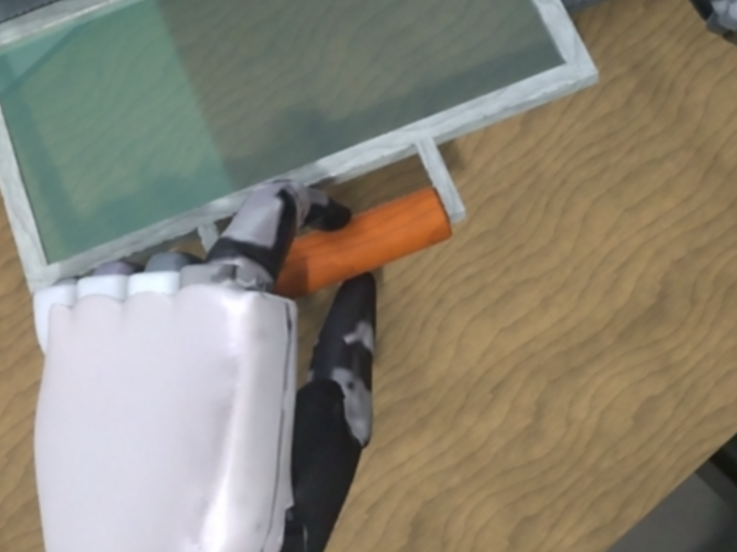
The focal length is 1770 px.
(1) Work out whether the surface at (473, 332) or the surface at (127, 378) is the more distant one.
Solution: the surface at (473, 332)
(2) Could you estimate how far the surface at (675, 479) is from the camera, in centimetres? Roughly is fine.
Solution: about 65 centimetres
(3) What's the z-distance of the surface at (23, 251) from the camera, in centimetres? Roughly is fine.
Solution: about 58 centimetres
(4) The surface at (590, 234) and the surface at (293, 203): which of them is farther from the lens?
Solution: the surface at (590, 234)
